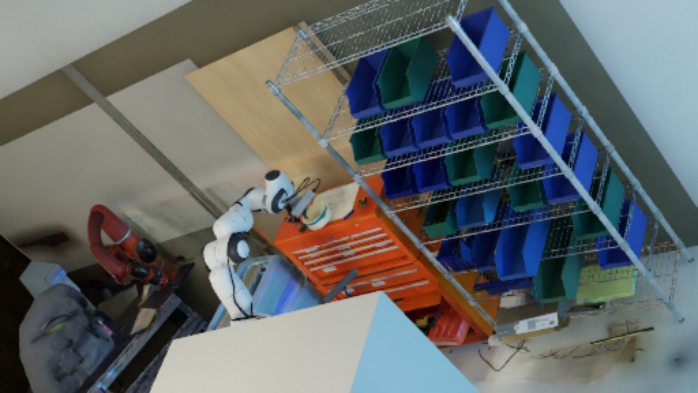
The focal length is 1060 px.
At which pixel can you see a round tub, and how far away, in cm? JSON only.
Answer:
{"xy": [314, 220], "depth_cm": 470.4}

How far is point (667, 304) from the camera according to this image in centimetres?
436.2

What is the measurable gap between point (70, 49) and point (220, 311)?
1.406 meters

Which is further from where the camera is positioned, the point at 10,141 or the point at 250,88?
the point at 10,141

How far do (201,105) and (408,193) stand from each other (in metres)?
1.107

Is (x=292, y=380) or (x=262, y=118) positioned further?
(x=262, y=118)

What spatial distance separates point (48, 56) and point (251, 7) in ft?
3.753

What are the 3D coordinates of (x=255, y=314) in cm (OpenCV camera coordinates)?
(-37.3, 47.1, 421.9)

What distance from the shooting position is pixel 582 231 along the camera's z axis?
4305 millimetres

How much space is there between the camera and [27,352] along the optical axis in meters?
5.497

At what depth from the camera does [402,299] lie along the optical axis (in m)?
5.017

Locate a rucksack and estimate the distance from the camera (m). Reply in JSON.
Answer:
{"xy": [72, 328], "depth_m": 5.538}

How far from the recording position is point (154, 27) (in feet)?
14.939

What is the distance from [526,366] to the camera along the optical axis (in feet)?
15.806

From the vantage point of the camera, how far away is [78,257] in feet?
20.004

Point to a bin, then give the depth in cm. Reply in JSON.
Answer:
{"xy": [406, 83], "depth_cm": 411.2}

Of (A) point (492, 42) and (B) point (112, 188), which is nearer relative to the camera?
(A) point (492, 42)

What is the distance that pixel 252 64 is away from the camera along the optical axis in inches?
178.74

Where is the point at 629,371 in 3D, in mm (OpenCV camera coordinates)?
(1177, 736, 4438)

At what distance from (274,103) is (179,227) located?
123.0 centimetres
